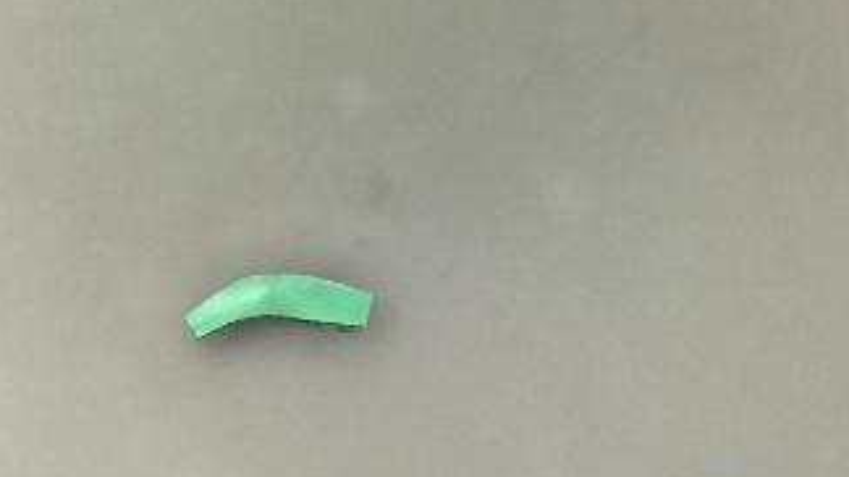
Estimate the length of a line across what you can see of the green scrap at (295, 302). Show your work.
Physical size ≈ 3.6 cm
Edge pixels: (194, 310), (372, 296)
Size in pixels = √((372 - 194)² + (310 - 296)²) = 179 px
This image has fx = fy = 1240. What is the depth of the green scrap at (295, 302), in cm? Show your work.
Distance = focal length × physical size / size in pixels = 1240 × 3.6 / 179 = 24.9 cm
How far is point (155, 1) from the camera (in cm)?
29.5
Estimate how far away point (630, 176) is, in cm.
26.7
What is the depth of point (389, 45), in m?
0.286
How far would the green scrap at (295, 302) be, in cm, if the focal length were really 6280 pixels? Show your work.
Distance = focal length × physical size / size in pixels = 6280 × 3.6 / 179 = 126.3 cm
